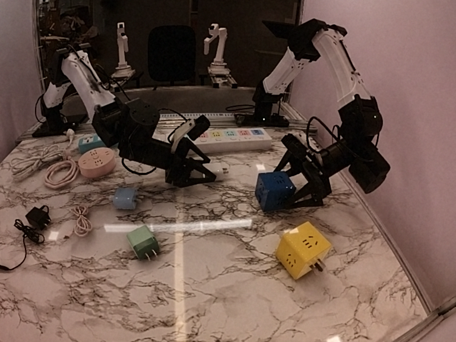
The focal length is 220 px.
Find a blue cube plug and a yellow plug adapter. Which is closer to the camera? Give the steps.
Blue cube plug: pixel (279, 189), depth ≈ 40.7 cm
Yellow plug adapter: pixel (293, 248), depth ≈ 30.4 cm
Comparison: 30.4 < 40.7
Answer: yellow plug adapter
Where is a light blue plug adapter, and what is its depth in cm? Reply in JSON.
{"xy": [125, 200], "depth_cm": 39.9}
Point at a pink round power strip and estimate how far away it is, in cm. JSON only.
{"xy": [93, 167], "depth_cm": 46.7}
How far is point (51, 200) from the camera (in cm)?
40.1
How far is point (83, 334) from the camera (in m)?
0.207
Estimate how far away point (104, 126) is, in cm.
39.2
